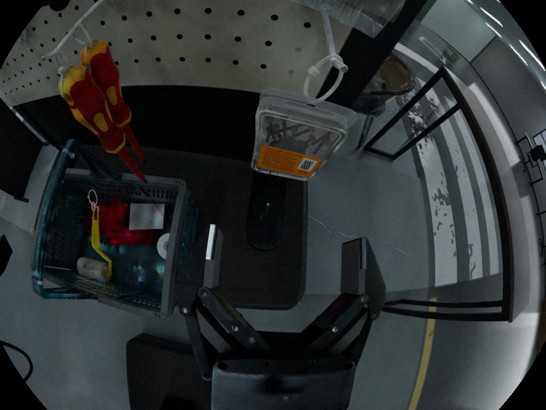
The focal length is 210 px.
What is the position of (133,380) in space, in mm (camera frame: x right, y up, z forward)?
(-680, -854, 598)

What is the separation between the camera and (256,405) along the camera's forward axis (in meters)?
0.076

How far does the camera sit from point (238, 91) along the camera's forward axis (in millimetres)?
276

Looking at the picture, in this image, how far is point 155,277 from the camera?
0.364 meters

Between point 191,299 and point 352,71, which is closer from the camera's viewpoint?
point 191,299

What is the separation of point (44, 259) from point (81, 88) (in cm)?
19.0

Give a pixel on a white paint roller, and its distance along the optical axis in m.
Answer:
[105,269], 0.316 m

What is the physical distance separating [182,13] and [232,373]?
0.263 m

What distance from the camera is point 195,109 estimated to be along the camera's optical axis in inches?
12.49

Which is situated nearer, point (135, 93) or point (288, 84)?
point (288, 84)

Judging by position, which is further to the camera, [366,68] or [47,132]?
[47,132]

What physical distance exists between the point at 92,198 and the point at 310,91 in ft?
1.697

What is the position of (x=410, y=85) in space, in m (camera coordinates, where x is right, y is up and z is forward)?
(0.778, 0.675, 0.876)

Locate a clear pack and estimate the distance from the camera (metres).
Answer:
[299,148], 0.159 metres

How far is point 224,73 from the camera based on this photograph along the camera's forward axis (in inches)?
7.58

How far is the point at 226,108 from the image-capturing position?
0.314 meters

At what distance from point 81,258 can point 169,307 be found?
0.905 ft

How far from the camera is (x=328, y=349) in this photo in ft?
0.358

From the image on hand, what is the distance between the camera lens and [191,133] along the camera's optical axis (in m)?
0.387

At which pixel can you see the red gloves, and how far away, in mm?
(143, 219), 364 mm
